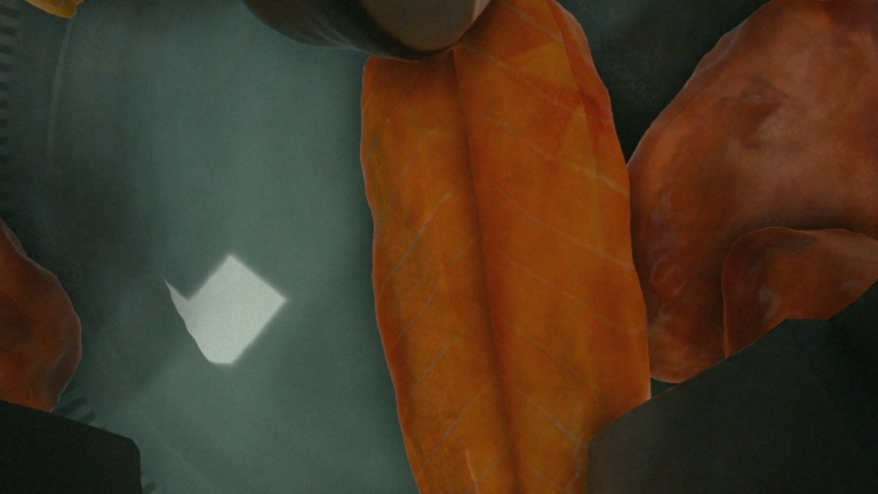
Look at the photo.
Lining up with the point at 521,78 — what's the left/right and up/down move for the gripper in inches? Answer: Move 0.8 inches to the right and 1.2 inches up.
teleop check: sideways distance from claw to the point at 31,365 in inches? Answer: 1.6 inches to the left, roughly.
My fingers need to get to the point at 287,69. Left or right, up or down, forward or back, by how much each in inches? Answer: Should be 0.5 inches to the left, 1.0 inches up and 2.3 inches forward.
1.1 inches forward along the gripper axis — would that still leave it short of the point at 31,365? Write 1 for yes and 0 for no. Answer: 0
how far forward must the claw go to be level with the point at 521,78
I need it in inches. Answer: Close to 1.2 inches.
